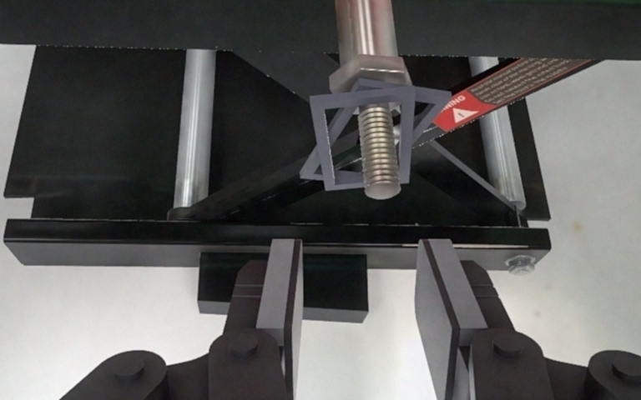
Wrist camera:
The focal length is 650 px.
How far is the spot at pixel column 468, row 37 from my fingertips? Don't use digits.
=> one hundred forty-eight millimetres
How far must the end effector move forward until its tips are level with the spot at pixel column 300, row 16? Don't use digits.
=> one hundred twenty-five millimetres
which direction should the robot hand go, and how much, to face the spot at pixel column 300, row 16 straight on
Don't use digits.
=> left: seventeen millimetres, up: forty-one millimetres
